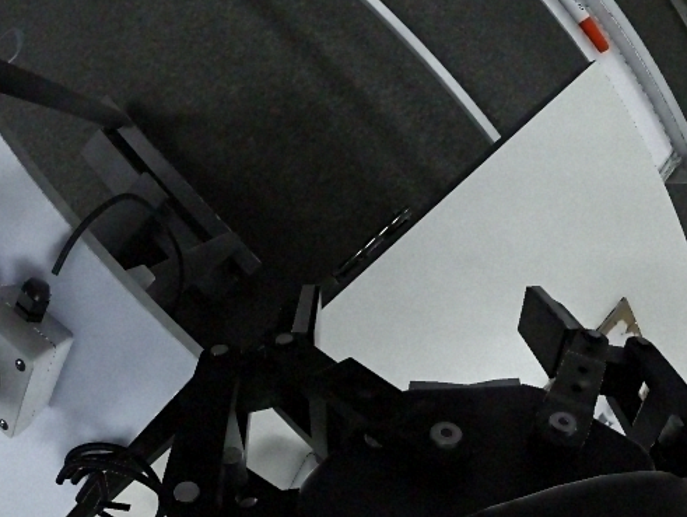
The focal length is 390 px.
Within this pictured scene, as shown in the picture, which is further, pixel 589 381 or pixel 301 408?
pixel 301 408

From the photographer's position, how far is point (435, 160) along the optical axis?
1020mm

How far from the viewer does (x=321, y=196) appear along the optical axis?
0.991 metres

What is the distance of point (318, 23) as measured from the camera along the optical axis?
94.0 cm

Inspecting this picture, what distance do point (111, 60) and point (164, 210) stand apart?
1.609 feet

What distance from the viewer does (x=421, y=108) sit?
100.0 cm

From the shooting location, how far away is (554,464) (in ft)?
0.212

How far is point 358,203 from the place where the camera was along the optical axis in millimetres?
1005

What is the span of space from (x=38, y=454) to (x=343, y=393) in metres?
0.331

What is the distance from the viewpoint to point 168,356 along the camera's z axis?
24.5cm

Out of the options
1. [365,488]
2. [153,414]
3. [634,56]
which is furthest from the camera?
[634,56]

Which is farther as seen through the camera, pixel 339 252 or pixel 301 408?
pixel 339 252

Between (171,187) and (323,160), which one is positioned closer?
(171,187)

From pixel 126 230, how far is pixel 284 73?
0.554 metres

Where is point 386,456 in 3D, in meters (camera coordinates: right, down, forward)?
(0.009, 0.040, 0.073)

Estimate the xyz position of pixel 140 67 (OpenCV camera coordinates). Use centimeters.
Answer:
(-54.9, -52.4, 88.9)

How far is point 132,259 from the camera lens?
94.0 centimetres

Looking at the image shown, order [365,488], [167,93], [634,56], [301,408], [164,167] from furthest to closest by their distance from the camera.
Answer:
[167,93], [164,167], [634,56], [301,408], [365,488]

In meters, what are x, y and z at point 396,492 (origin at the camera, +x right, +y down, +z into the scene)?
(0.010, 0.044, 0.064)

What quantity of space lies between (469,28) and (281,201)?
2.467 feet

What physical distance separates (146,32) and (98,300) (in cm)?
99.6

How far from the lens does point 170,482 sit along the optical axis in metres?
0.062

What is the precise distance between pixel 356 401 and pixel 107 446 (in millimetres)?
263
